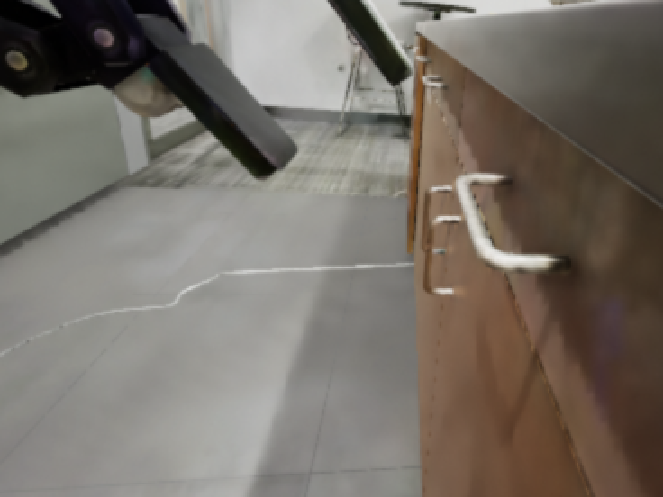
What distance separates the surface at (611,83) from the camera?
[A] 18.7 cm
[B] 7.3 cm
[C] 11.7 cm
[B] 7.3 cm
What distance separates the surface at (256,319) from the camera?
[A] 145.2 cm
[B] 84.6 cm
[A] 145.2 cm
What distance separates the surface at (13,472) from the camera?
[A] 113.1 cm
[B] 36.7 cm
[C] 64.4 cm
[A] 113.1 cm
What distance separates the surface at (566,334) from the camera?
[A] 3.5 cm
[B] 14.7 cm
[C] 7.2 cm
[B] 14.7 cm
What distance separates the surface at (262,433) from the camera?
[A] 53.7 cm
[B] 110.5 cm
[B] 110.5 cm
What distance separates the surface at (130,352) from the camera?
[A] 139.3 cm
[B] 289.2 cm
[A] 139.3 cm
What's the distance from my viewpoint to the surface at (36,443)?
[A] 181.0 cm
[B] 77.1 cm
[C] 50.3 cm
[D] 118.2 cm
[D] 118.2 cm
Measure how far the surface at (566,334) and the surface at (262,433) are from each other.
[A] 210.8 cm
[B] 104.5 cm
[B] 104.5 cm
